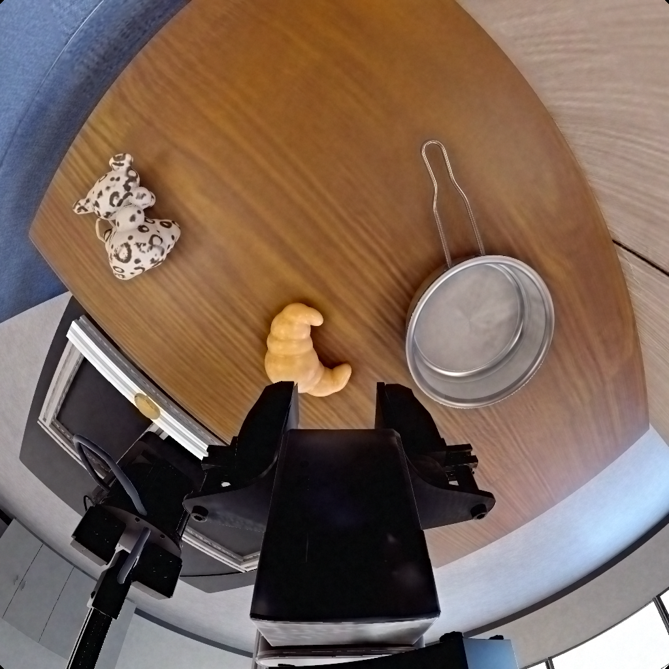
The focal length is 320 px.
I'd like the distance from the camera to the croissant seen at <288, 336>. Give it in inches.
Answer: About 7.3 inches from the camera.
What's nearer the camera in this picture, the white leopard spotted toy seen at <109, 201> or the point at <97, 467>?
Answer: The white leopard spotted toy seen at <109, 201>, it seems.
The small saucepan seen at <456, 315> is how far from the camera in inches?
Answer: Depth: 7.9 inches.
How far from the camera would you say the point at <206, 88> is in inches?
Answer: Roughly 5.7 inches from the viewpoint.
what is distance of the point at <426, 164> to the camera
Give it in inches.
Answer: 5.5 inches from the camera.
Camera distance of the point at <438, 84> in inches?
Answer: 5.6 inches.
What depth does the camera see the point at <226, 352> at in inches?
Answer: 8.5 inches from the camera.
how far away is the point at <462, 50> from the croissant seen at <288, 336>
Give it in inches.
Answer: Around 8.2 inches.
